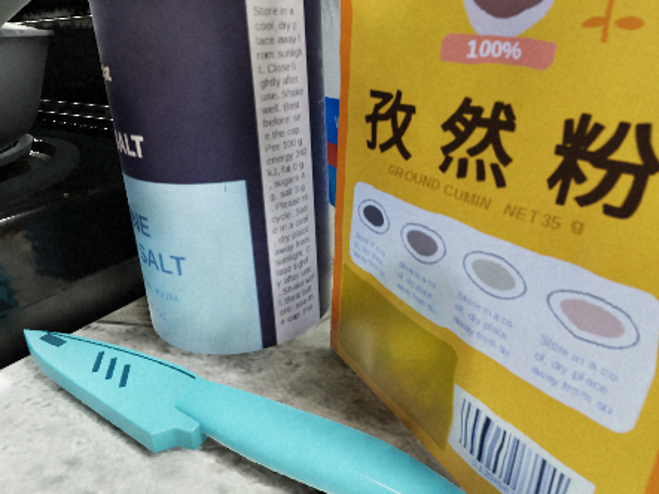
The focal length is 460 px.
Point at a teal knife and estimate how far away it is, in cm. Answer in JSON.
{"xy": [139, 396], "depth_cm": 15.1}
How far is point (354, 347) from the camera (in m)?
0.167
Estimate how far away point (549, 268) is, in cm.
9.9
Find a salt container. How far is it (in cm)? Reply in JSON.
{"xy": [258, 255], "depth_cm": 17.1}
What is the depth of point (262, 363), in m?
0.177
